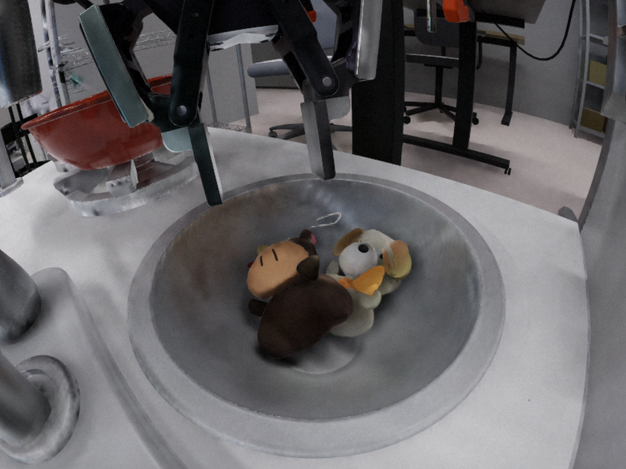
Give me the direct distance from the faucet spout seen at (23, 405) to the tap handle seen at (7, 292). Approx. 46 millimeters.
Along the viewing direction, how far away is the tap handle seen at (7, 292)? Approx. 57 millimeters.
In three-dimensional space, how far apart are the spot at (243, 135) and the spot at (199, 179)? Approx. 104 millimeters.
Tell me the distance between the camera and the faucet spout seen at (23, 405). Approx. 34 millimeters.
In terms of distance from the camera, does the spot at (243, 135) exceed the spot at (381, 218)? Yes.
